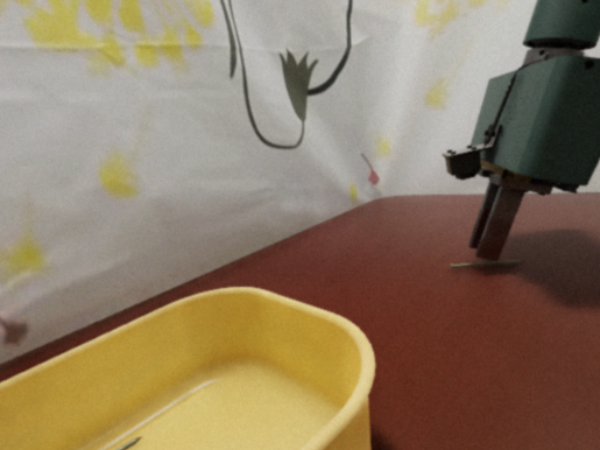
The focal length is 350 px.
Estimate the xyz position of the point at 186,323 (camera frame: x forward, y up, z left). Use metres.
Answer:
(0.241, -0.069, 0.080)

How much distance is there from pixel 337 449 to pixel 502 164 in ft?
0.796

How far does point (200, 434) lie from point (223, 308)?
0.077 meters

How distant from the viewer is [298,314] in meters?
0.200

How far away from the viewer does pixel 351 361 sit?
0.169m

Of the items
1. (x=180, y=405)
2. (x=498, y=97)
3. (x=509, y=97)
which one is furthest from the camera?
(x=498, y=97)

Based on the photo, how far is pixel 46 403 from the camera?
7.44 inches

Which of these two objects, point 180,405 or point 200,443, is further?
point 180,405

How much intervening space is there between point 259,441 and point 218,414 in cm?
3.7

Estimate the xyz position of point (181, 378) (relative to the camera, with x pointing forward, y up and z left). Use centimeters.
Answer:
(23.8, -10.6, 8.3)

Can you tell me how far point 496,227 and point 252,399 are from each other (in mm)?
244

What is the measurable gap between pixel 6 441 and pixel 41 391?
0.027 m

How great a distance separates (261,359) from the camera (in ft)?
0.792

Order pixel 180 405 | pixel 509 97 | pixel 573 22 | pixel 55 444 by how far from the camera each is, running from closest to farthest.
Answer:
pixel 55 444 < pixel 180 405 < pixel 573 22 < pixel 509 97

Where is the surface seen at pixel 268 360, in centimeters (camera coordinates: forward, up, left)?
(23.7, -9.3, 2.2)

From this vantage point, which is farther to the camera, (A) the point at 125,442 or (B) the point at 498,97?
(B) the point at 498,97

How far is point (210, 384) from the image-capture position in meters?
0.240

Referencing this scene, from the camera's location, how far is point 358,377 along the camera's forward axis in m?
0.161

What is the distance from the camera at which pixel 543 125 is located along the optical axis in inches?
9.08

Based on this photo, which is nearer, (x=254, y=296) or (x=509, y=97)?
(x=254, y=296)

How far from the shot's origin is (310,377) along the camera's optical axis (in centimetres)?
20.4

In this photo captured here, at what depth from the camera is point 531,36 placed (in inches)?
10.77

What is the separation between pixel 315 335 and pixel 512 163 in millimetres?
188
